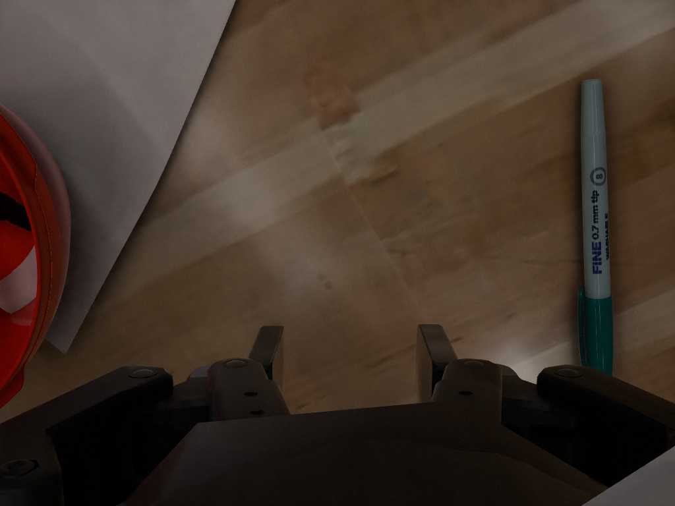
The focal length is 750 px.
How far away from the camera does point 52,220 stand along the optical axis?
10.04 inches

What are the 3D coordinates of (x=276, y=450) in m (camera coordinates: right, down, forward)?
(-0.005, 0.017, 0.065)

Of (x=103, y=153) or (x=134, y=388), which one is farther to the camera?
(x=103, y=153)

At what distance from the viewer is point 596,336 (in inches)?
12.81

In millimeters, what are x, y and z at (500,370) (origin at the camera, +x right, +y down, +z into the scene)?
(34, 25, 157)

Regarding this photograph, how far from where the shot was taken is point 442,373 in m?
0.166

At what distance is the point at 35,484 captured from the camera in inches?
4.16

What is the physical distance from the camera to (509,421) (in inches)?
5.98

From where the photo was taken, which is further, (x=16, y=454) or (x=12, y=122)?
(x=12, y=122)

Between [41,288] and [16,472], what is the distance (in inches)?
5.96

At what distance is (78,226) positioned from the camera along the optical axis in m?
0.319

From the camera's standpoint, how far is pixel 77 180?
0.316 meters

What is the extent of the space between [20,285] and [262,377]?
0.217 meters

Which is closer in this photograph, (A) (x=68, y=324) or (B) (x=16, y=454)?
(B) (x=16, y=454)

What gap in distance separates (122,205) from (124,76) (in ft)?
0.174

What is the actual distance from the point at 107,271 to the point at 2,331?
0.171 feet

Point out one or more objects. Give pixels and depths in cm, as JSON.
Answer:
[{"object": "green capped marker", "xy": [589, 153], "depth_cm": 30.9}]

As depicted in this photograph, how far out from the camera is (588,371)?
15.3cm
